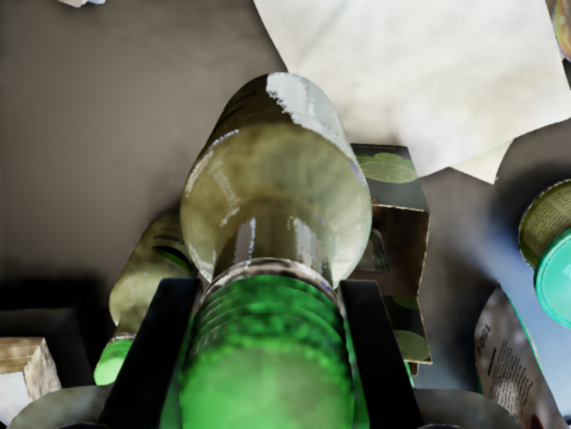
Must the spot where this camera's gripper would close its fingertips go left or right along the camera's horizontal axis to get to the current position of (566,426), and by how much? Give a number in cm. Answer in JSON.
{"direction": "right", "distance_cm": 15.2}

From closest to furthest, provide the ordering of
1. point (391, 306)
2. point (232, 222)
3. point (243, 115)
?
point (232, 222)
point (243, 115)
point (391, 306)

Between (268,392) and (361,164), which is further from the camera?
(361,164)

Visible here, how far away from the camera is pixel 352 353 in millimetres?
79

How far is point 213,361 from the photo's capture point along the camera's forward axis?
0.074 meters

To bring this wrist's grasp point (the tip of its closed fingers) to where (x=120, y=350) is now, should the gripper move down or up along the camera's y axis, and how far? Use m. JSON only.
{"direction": "down", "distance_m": 0.049}

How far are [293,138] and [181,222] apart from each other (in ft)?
0.111

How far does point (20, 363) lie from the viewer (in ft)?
1.302

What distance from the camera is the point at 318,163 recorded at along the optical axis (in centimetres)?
12.7

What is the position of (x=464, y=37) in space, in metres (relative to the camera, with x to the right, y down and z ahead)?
(0.116, -0.115, 0.372)

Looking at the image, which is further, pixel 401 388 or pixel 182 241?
pixel 182 241

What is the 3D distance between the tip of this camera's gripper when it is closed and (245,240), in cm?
1.5

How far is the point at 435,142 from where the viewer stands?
15.68 inches

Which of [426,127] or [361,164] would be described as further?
[426,127]

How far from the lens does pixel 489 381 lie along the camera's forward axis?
0.433 meters

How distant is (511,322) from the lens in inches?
16.03

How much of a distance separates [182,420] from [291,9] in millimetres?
331

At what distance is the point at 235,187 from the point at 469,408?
0.071 meters

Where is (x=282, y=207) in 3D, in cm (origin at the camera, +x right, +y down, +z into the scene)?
(-0.1, -0.1, 11.6)

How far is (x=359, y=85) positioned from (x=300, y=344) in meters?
0.333

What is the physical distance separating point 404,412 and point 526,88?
359 mm

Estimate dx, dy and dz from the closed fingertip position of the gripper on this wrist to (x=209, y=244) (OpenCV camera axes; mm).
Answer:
(-15, -13, 28)

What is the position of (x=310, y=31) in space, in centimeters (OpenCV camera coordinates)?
(1.7, -11.9, 37.2)

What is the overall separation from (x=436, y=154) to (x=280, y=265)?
332mm

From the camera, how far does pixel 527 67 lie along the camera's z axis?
37.3cm

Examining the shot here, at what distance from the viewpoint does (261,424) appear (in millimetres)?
78

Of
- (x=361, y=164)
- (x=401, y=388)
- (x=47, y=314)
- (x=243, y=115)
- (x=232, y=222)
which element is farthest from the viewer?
(x=47, y=314)
